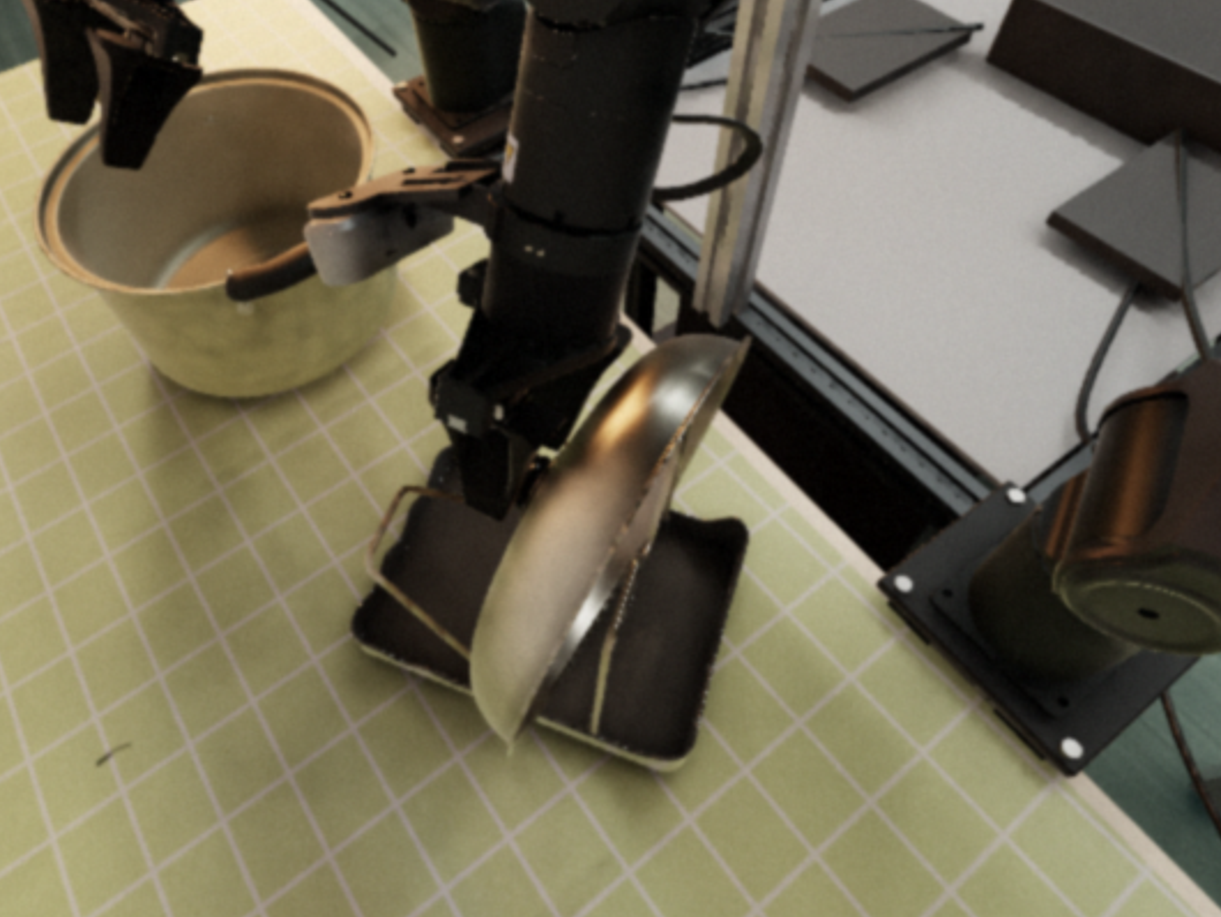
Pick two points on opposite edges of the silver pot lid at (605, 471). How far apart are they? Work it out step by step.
True span ~ 16.8 cm
Edges: (475, 700), (684, 334)
Span in the image = sqrt((684 - 475)**2 + (700 - 334)**2) = 421 px
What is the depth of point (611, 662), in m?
0.436
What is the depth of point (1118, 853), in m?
0.371
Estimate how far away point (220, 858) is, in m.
0.399
